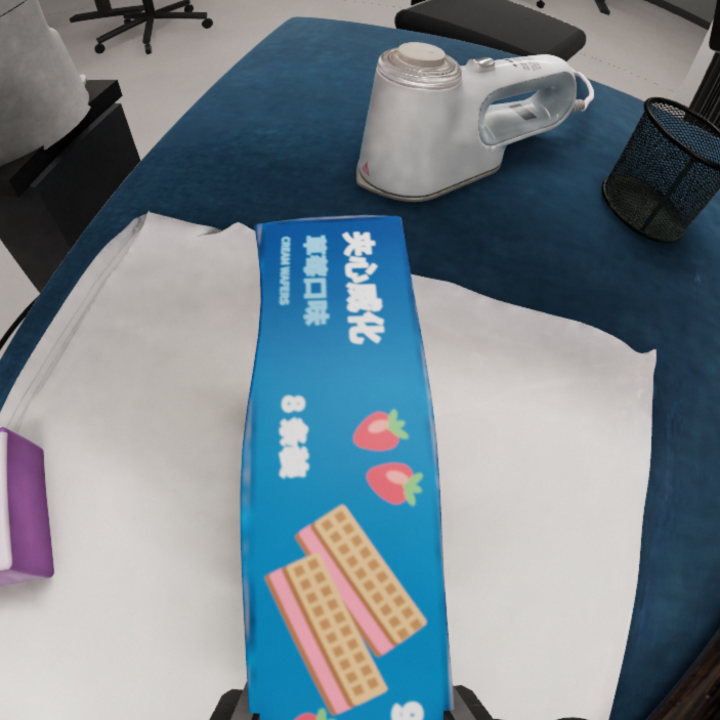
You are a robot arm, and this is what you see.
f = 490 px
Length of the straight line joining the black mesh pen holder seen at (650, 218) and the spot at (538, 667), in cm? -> 33.3
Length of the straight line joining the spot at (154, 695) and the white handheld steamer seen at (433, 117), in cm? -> 36.7
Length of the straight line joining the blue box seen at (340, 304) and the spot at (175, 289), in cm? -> 17.1
